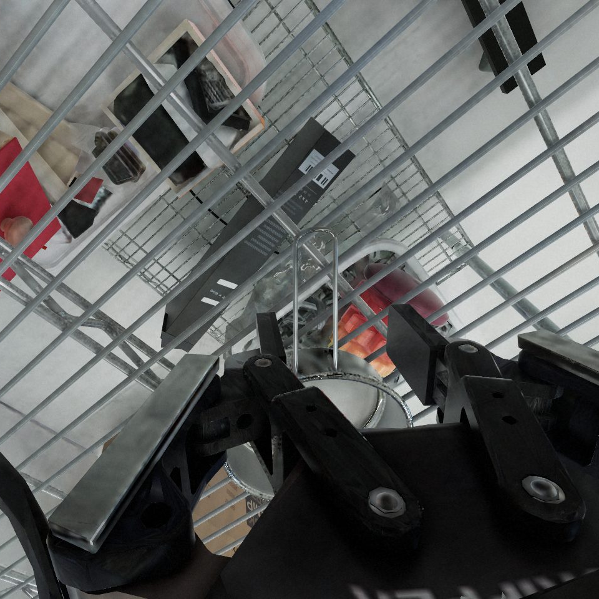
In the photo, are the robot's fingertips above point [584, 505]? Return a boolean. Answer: true
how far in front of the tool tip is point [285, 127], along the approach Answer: about 22 mm
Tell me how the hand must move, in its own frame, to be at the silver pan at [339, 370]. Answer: 11 mm right / 30 mm down / 19 mm forward
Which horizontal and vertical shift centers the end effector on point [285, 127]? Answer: 17 mm left / 75 mm up
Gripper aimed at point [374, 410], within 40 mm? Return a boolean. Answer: false
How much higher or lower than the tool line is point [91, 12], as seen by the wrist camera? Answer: 110 mm up
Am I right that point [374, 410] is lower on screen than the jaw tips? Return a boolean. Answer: true
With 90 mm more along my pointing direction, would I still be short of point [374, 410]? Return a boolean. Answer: false
